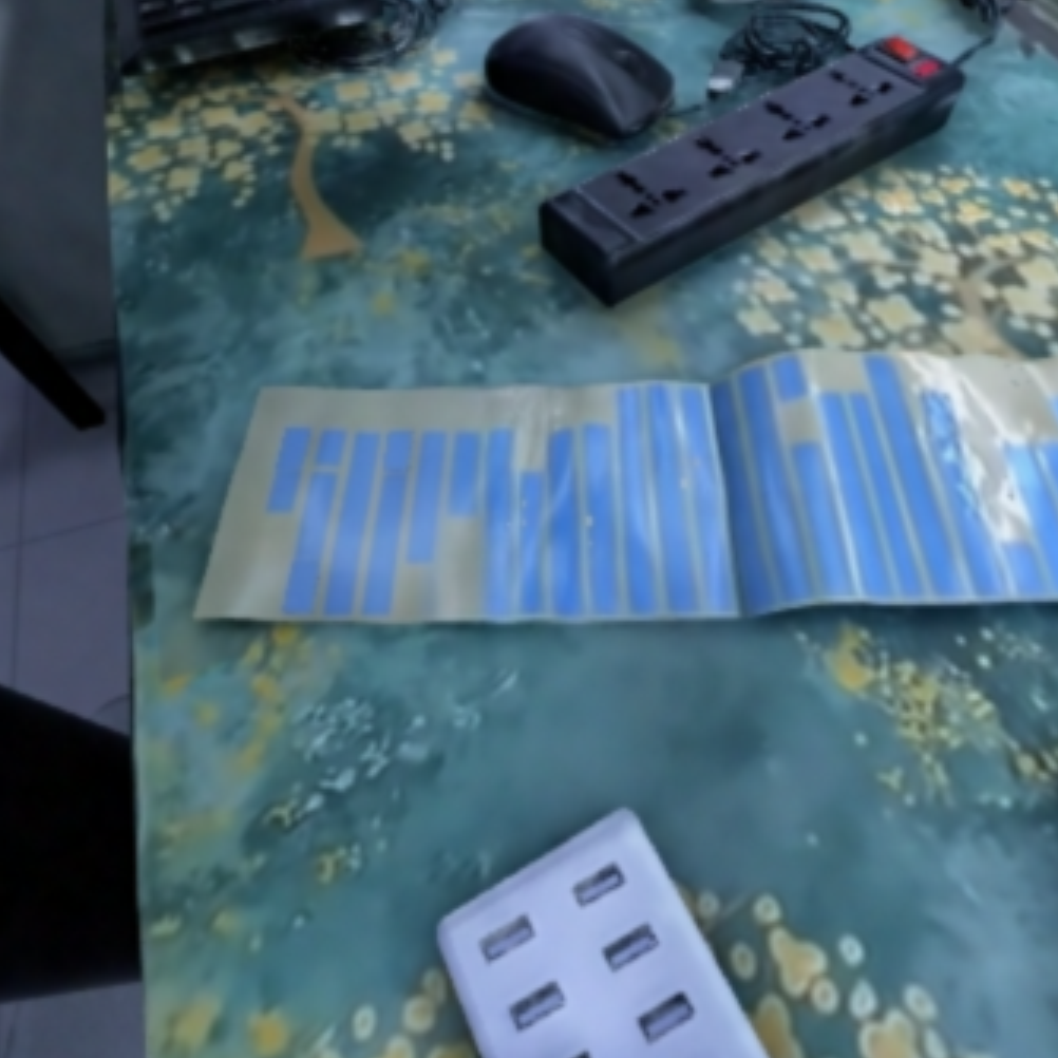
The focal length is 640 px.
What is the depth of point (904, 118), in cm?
31.1
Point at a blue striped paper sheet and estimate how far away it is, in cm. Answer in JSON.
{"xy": [473, 527], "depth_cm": 23.2}
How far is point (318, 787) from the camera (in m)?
0.195
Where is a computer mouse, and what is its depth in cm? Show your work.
Pixel: (600, 87)
Endpoints: (494, 39), (670, 104)
Size in pixels = sqrt((670 - 494)^2 + (104 - 39)^2) = 188 px
Actual size ≈ 10.3 cm
Distance = focal length * actual size / size in pixels = 640 * 10.3 / 188 = 35.1 cm
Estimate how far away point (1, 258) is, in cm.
101.6
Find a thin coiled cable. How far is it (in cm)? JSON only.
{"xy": [733, 80], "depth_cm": 35.6}
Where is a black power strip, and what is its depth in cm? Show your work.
Pixel: (834, 131)
Endpoints: (728, 111), (782, 218)
Size in pixels = sqrt((782 - 728)^2 + (218 - 111)^2) = 120 px
Actual size ≈ 5.7 cm
Distance = focal length * actual size / size in pixels = 640 * 5.7 / 120 = 30.4 cm
